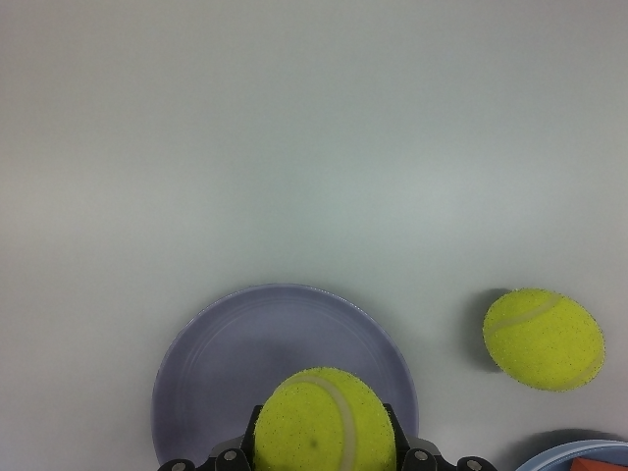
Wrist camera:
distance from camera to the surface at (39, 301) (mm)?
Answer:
About 258 millimeters
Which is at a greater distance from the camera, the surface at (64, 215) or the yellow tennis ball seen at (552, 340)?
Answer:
The surface at (64, 215)
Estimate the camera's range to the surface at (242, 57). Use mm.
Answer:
About 253 millimeters
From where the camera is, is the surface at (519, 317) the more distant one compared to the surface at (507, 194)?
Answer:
No
